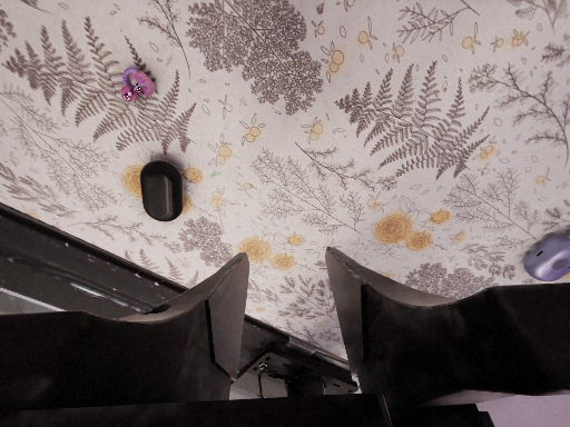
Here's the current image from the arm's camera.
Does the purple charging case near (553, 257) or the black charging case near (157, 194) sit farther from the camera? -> The purple charging case.
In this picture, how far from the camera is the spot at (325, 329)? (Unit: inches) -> Approximately 15.7 in.
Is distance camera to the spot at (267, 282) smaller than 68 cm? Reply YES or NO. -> YES.
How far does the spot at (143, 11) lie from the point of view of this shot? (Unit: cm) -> Approximately 19.6 cm.
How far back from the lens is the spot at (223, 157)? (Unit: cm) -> Approximately 25.5 cm.
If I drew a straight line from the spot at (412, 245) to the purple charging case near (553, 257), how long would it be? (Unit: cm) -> Approximately 16.1 cm.
